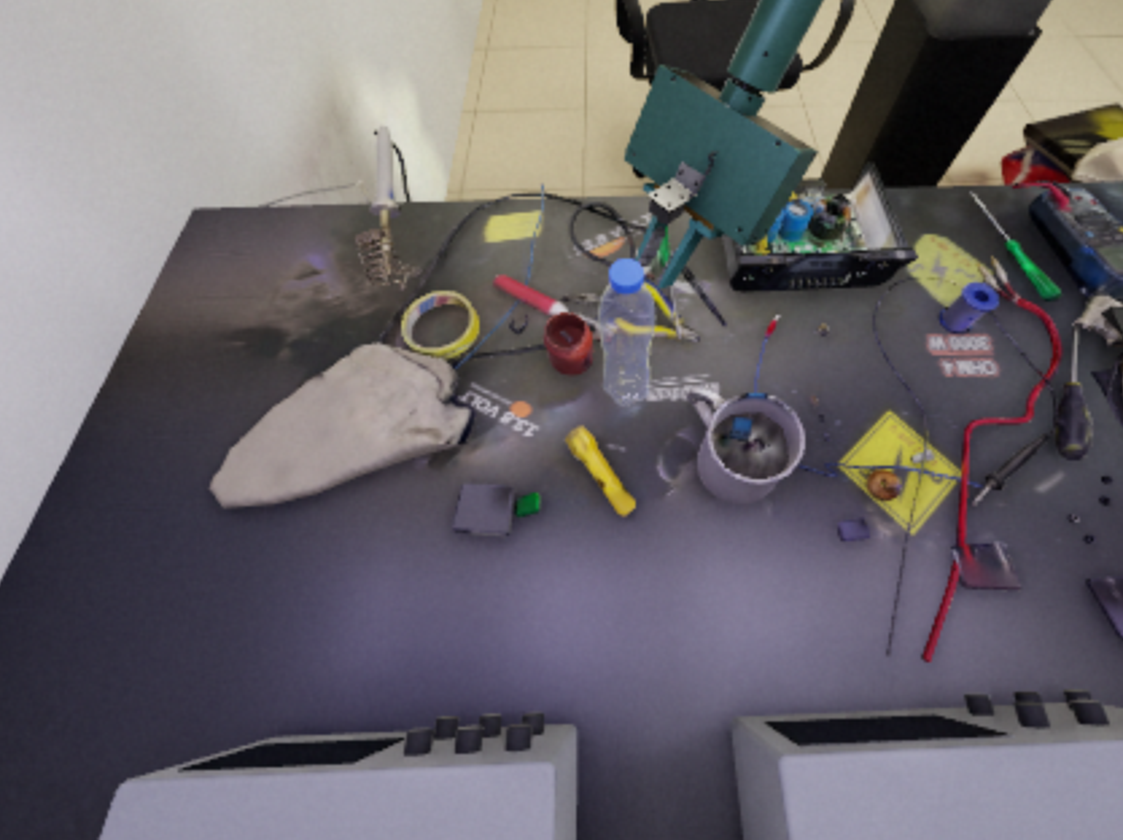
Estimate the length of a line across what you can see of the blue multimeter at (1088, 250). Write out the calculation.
Real size ≈ 9.9 cm
Edges: (1068, 271), (1120, 219)
Size in pixels = sqrt((1120 - 1068)^2 + (271 - 219)^2) = 74 px
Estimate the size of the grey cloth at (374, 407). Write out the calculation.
Real size ≈ 25.2 cm
Edges: (226, 457), (457, 380)
Size in pixels = sqrt((457 - 226)^2 + (457 - 380)^2) = 243 px
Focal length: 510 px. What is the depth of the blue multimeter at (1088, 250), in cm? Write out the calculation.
Depth = focal length * real size / size in pixels = 510 * 9.9 / 74 = 68.2 cm
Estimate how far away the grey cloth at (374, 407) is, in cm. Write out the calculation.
Depth = focal length * real size / size in pixels = 510 * 25.2 / 243 = 52.9 cm
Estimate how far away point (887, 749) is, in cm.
30.0
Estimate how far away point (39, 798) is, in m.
0.412
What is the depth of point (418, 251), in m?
0.690
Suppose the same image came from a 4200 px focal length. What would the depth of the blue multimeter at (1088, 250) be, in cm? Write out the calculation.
Depth = focal length * real size / size in pixels = 4200 * 9.9 / 74 = 561.9 cm
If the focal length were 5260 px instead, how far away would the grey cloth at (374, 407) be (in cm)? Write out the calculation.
Depth = focal length * real size / size in pixels = 5260 * 25.2 / 243 = 545.5 cm
